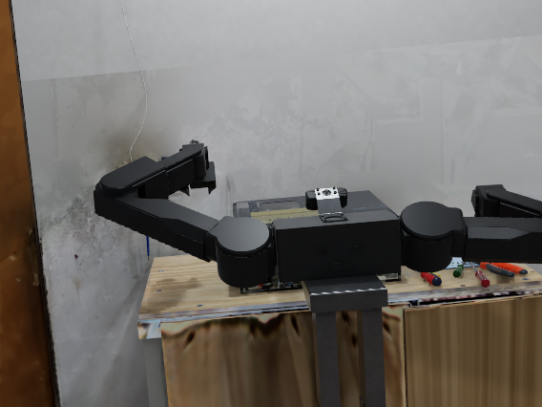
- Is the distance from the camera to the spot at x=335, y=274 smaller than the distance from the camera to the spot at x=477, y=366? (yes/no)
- yes
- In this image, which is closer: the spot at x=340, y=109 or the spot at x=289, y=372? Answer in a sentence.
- The spot at x=289, y=372 is the nearer one.
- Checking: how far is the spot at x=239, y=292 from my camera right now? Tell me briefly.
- Somewhere near 216 centimetres.
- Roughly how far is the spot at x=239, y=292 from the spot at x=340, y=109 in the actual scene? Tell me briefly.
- 74 centimetres
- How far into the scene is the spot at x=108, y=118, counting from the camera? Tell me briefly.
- About 253 centimetres from the camera.
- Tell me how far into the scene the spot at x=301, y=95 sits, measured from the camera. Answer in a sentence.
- The depth is 256 centimetres.
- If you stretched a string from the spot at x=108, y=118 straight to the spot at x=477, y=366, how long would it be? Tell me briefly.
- roughly 132 centimetres
